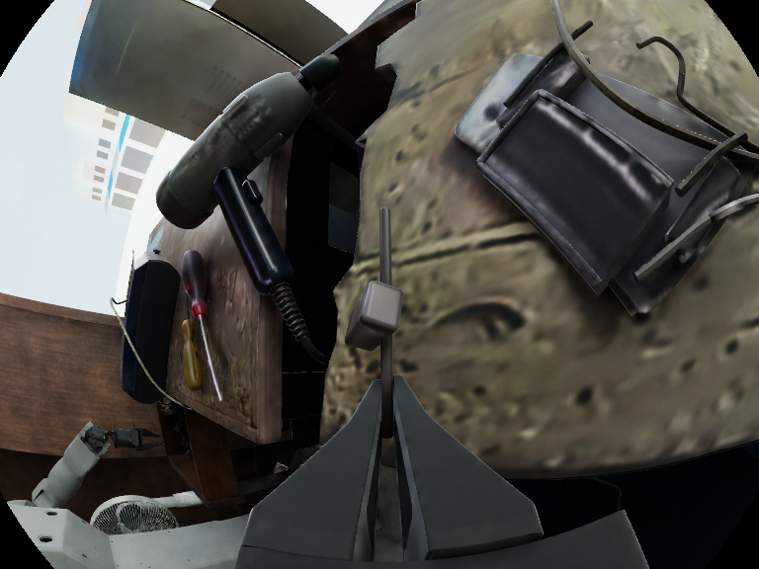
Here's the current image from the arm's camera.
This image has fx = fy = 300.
Operator: sideways offset the red handled screwdriver located at [192, 269] vs gripper
Give it in centimetres. Just the number. Positive means right.
Robot: -24.5
Operator: which way in the cam pic up or down so the jaws face the cable located at [603, 86]
Robot: up
Operator: What distance along the pointing axis separates the jaws from the red handled screwdriver located at [192, 269]? Give it in centimetres. Just the number.
Robot: 21.9
Operator: Looking at the wrist feed, should the fingers be moved up or down to point at the yellow handled screwdriver located at [194, 381]?
Robot: down
